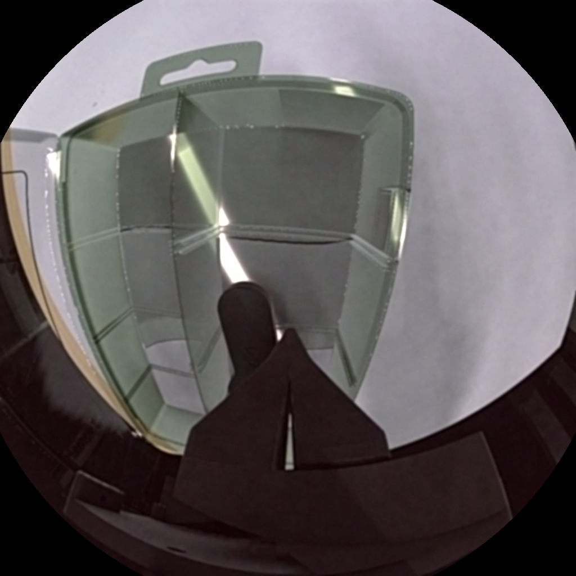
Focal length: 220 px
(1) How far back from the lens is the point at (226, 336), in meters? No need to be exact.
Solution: It's about 0.10 m away.
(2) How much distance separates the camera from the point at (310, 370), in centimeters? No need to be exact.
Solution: Roughly 7 cm from the viewpoint.
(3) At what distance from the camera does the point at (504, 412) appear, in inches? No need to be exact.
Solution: 20 in or so.
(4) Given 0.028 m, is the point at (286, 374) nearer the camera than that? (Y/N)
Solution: N.
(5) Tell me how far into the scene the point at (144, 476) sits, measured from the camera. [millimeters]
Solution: Approximately 711 mm.
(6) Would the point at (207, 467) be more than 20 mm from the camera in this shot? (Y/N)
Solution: Y.
